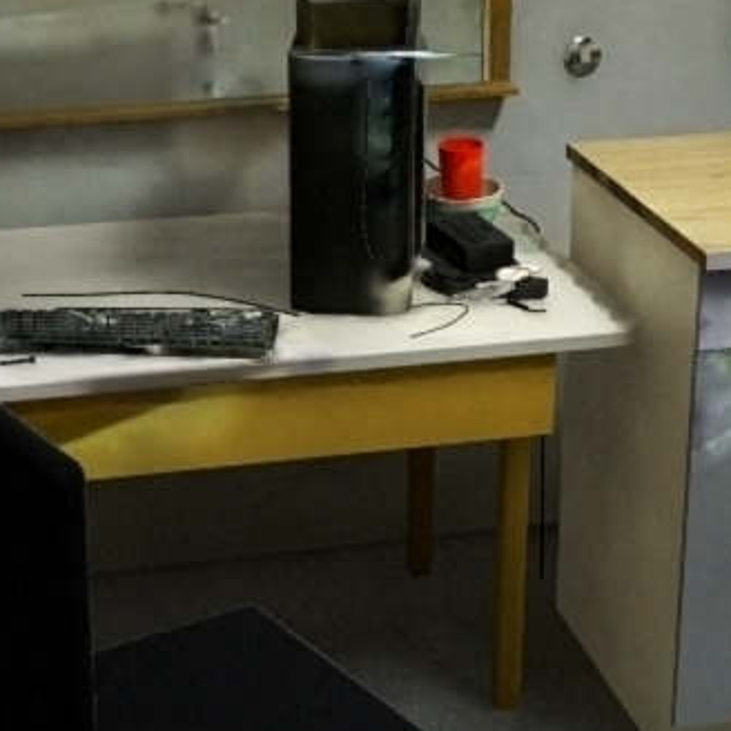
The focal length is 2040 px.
Measured in 3D, the distance from the computer located at (335, 96) to the keyboard located at (239, 339) is 40 centimeters.
Along the camera's viewing axis, the keyboard located at (239, 339) is 307 centimeters out.
From the lens, the computer located at (335, 96) is about 311 centimeters away.
In the real scene, the point at (330, 313) and the point at (433, 246) are separated by 35 centimeters, point to point.
The point at (433, 246) appears at a camera distance of 352 centimeters.
